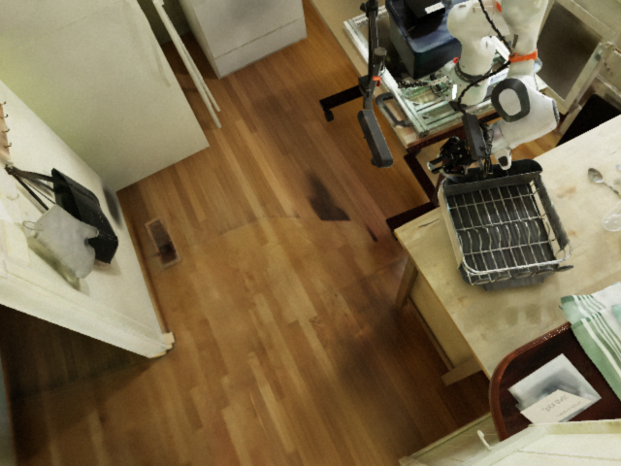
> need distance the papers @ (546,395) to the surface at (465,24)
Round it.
I'd say 4 ft.
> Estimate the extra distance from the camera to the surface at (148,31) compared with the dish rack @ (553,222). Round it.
2 ft farther.
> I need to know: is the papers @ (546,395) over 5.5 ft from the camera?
no
